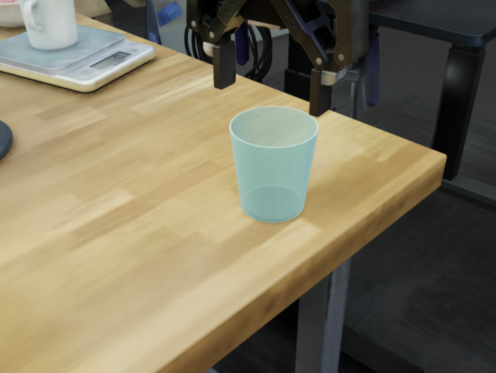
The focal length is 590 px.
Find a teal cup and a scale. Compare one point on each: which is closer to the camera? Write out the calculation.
Teal cup: at (267, 155), depth: about 47.4 cm
Scale: at (92, 47), depth: about 81.6 cm
Compare the depths: 47.4 < 81.6
Answer: teal cup
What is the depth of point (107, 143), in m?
0.646
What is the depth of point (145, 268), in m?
0.476
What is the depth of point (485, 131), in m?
2.158
